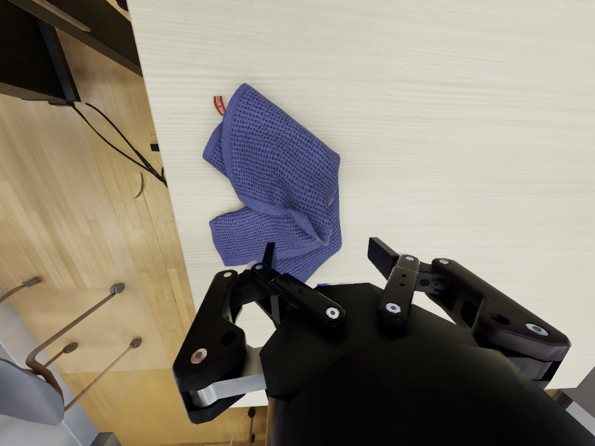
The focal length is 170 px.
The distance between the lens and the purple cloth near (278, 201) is 187 mm.
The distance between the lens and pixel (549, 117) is 228 mm.
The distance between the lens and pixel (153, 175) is 886 mm.
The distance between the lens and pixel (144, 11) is 176 mm.
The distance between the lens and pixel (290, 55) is 193 mm.
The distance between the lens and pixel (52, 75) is 622 mm.
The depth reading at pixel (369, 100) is 211 mm.
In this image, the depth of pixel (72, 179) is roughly 876 mm.
